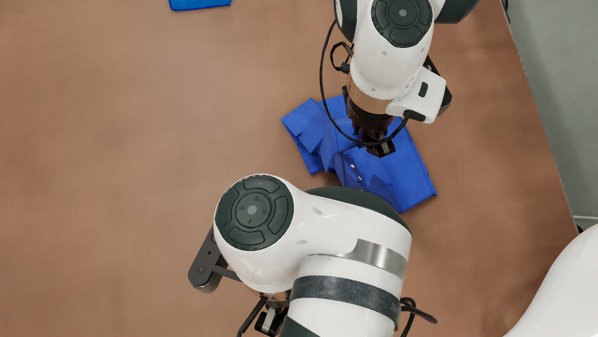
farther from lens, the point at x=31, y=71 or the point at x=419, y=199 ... The point at x=31, y=71.
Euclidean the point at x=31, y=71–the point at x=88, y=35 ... 0.5 ft.
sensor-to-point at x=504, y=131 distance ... 4.0 ft.
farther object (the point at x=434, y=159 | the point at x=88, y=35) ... The point at x=88, y=35.
